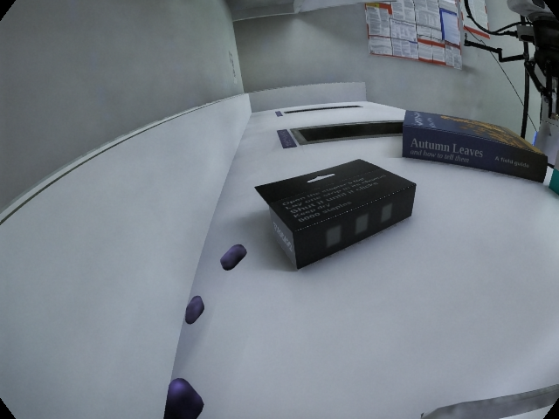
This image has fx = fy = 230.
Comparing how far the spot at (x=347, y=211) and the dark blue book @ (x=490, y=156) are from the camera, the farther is the dark blue book @ (x=490, y=156).
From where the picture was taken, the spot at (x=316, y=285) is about 5.2 in away.
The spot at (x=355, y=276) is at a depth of 5.2 in.
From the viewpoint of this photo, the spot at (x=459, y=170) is 9.4 in away.
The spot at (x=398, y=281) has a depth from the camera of 4.8 in.
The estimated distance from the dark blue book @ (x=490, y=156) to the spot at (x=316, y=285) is 11.7 in.
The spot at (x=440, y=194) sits 7.7 in from the camera.
